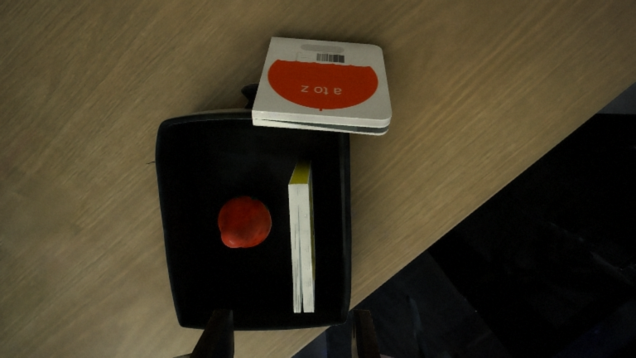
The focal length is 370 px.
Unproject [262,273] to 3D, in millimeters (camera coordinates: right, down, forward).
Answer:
(-51, 87, 343)

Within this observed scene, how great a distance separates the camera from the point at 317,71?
0.27m

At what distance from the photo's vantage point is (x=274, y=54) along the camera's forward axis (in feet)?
0.94

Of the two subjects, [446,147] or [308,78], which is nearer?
[308,78]

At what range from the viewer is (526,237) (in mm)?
1115

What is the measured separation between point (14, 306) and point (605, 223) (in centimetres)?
137.0

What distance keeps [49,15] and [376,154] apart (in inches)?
11.75

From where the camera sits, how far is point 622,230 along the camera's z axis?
111.1cm

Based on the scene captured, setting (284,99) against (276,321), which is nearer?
(284,99)

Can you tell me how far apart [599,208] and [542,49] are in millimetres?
508

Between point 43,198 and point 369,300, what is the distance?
98.0 cm

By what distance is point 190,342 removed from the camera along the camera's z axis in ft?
1.21

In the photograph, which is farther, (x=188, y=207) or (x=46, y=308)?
(x=46, y=308)

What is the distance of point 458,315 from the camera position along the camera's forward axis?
3.819 feet

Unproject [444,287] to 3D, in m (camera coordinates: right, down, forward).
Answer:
(0.389, 0.335, 1.146)

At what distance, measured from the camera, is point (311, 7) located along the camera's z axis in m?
0.31

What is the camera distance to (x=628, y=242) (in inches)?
44.03
